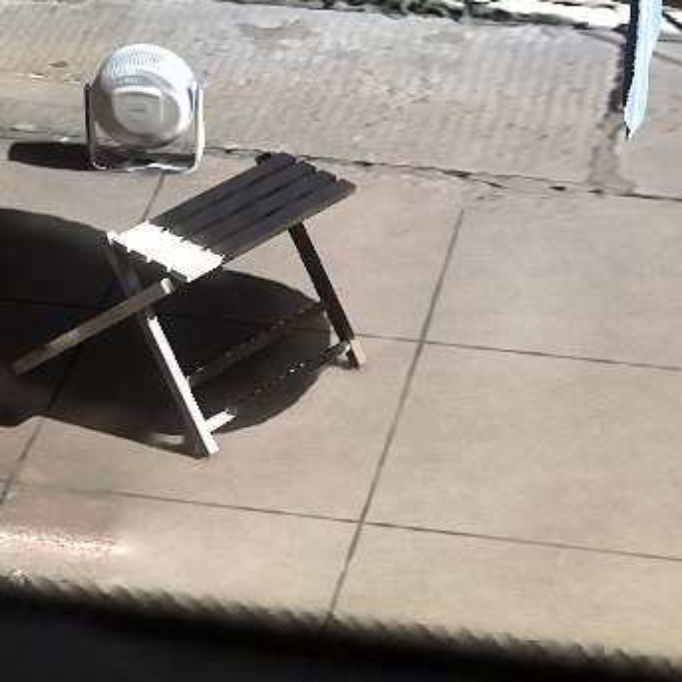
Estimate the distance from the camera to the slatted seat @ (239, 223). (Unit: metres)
Estimated at 4.41 metres.
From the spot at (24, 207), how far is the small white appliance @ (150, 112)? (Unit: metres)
The distance is about 0.26 metres.
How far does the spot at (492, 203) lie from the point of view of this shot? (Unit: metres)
Somewhere near 5.06 metres.
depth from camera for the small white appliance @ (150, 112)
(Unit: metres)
That's 5.07 metres.
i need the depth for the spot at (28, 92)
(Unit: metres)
I'd say 5.39 metres.
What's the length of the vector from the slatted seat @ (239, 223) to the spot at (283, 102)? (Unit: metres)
Close to 0.98 metres.
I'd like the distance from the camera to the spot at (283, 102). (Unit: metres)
Looks like 5.36 metres.
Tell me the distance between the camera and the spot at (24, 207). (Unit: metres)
It's about 5.06 metres away.
